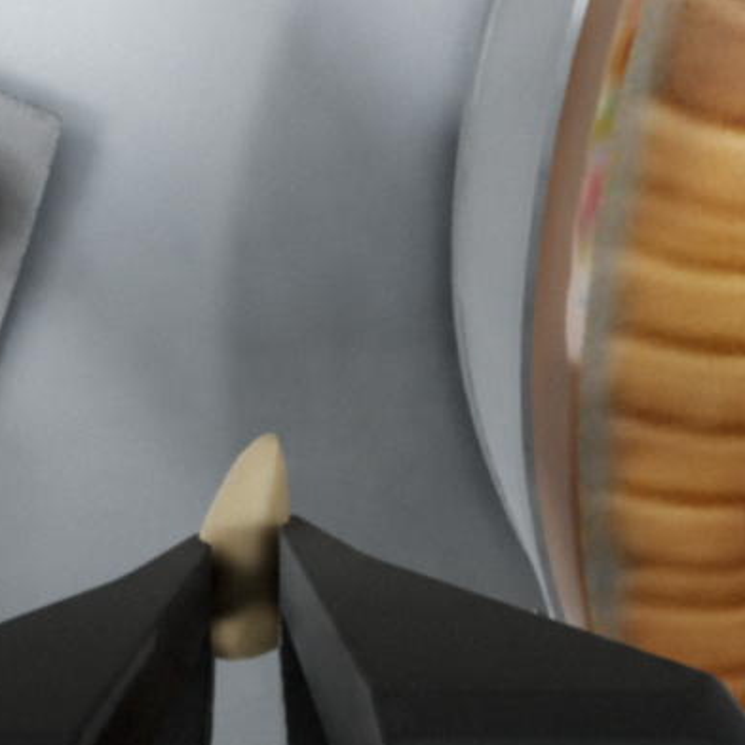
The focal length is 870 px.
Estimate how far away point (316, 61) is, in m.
0.23
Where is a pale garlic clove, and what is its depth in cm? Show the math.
Pixel: (227, 523)
Endpoints: (244, 450), (244, 659)
Apparent size = 659 - 450 = 209 px
Physical size ≈ 2.6 cm
Distance from the camera = focal length · physical size / apparent size = 870 · 2.6 / 209 = 10.8 cm
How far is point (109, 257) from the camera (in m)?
0.25
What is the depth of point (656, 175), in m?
0.12
